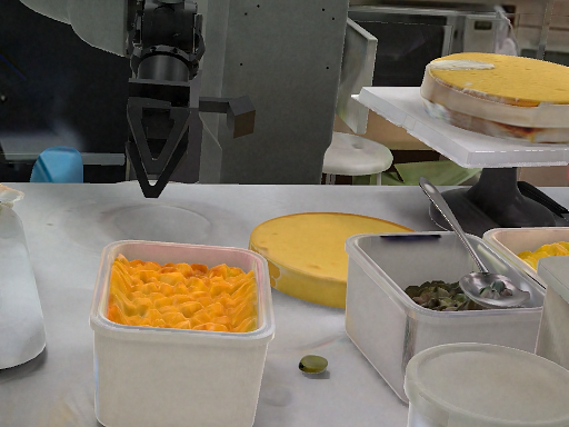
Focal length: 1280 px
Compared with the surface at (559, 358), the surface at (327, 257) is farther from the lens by 36 cm.
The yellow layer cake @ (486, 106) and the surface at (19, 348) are 68 cm apart.
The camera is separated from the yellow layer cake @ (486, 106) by 157 cm.
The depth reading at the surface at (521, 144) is 157 cm.
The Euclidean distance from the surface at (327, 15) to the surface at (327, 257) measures 57 cm.
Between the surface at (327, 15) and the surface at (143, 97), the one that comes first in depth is the surface at (143, 97).
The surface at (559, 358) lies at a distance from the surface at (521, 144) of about 50 cm.
